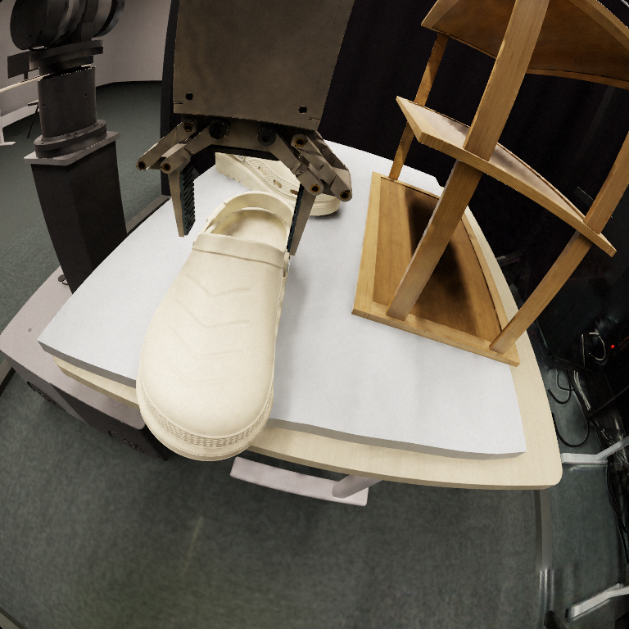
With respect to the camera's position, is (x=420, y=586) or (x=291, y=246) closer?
(x=291, y=246)

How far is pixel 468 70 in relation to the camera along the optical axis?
1.016 m

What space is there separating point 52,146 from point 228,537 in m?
0.892

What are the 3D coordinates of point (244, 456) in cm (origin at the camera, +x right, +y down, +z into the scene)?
(-19.4, 39.3, 76.8)

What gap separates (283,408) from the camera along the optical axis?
23.3cm

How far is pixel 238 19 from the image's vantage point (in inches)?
3.56

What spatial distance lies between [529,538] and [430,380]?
3.489 ft

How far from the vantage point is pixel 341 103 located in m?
1.262

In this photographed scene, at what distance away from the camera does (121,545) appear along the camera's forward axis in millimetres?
505

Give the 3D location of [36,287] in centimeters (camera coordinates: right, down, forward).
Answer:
(-120.1, -11.9, 92.9)

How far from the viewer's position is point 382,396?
0.854 feet

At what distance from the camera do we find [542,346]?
4.645ft

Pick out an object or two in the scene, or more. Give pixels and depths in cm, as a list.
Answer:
- beige clog (196, 367): 17.0 cm

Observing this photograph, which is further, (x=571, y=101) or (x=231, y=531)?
(x=571, y=101)

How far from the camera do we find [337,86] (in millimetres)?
1211

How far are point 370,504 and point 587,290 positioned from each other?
4.870ft

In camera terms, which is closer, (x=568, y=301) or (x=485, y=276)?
(x=485, y=276)

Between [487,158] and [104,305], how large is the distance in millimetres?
363
